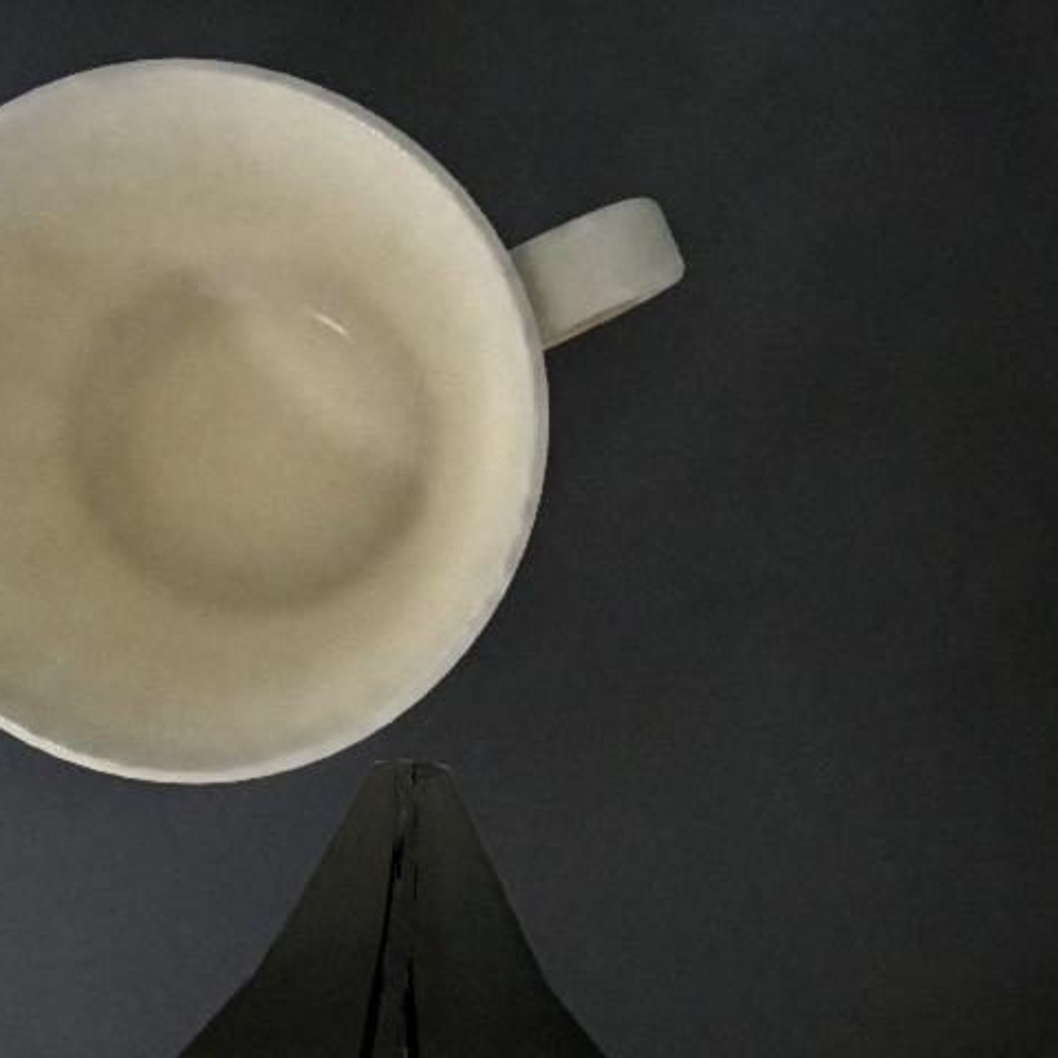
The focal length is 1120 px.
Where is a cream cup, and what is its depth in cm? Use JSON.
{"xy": [117, 549], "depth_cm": 19.3}
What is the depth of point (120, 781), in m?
0.21
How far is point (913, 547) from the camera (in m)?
0.20
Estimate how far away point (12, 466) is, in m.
0.18
